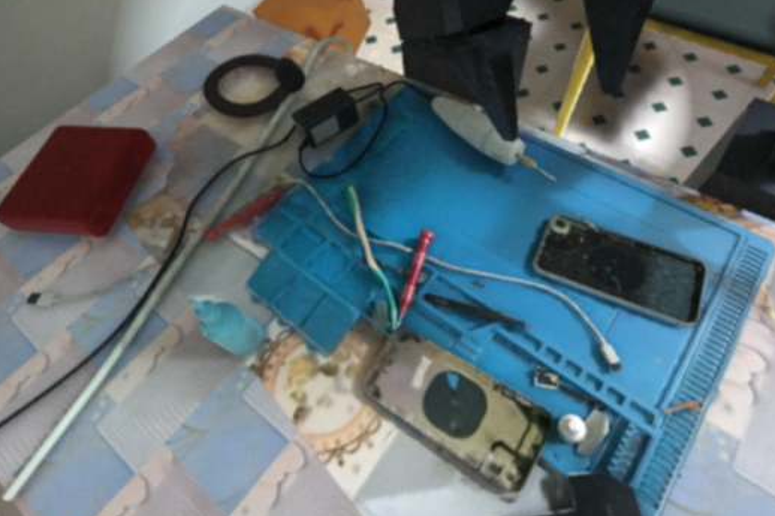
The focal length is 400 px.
[request] gripper aperture needed for the gold phone back housing seen at <512, 443> in centimetres?
[reply] 6.9 cm
[request] Depth-wise, which is further back, the thick white cable seen at <14, 491> or the black power cable seen at <304, 145>?
[reply] the black power cable
[request] Of the dark red case seen at <68, 181> and the gold phone back housing seen at <512, 443>, which is a longer way from the camera?
[reply] the dark red case
